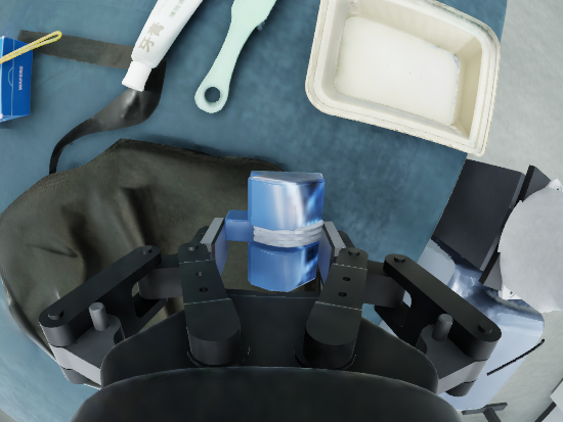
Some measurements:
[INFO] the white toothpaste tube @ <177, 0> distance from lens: 8.2 in
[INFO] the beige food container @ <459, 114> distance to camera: 10.2 in
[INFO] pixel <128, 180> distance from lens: 9.0 in
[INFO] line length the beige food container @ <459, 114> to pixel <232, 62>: 9.2 in
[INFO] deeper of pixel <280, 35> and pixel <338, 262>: pixel <280, 35>
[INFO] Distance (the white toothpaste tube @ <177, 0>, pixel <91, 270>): 11.3 in
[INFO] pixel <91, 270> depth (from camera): 10.5 in
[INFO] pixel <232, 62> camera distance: 9.3 in
